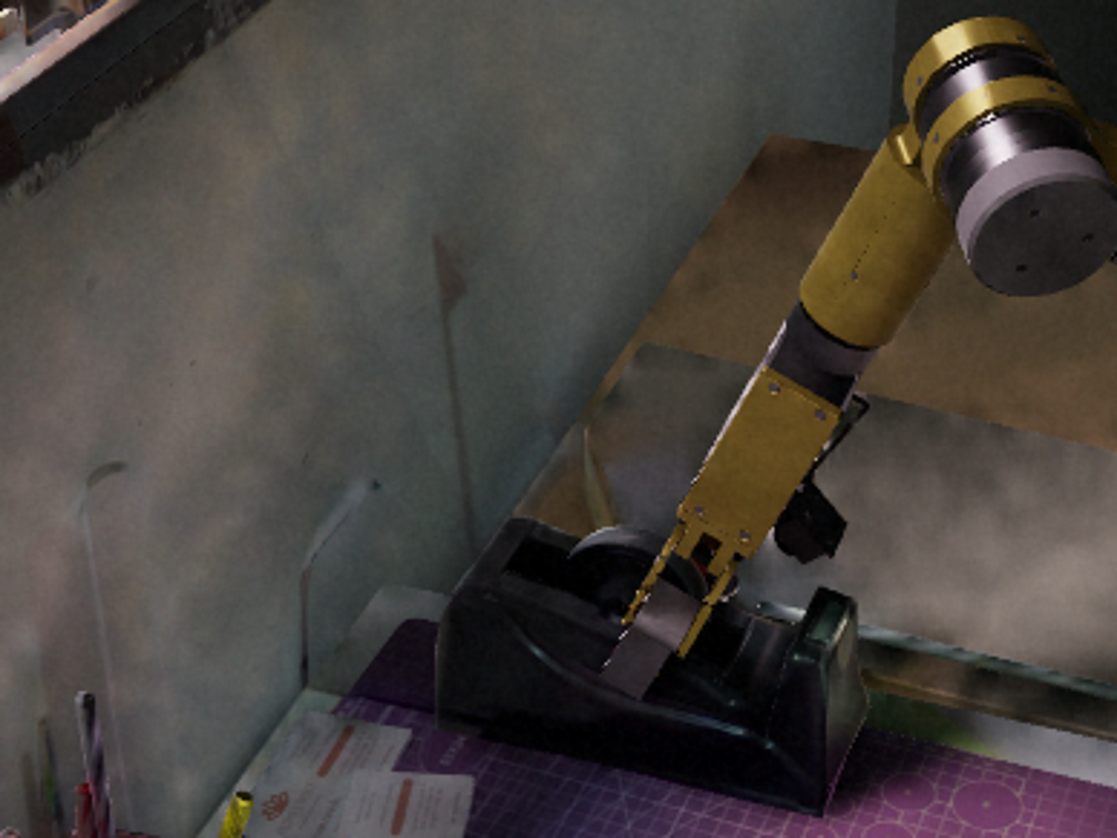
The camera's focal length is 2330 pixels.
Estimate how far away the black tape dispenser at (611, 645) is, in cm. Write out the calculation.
True size ~ 21.3 cm
Opposite edges: (446, 607), (869, 705)
Size in pixels = sqrt((869 - 446)**2 + (705 - 607)**2) = 434 px
Distance = focal length * true size / size in pixels = 2330 * 21.3 / 434 = 114.4 cm
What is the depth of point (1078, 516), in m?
1.372
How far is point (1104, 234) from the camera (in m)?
0.893
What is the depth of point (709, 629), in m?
1.155
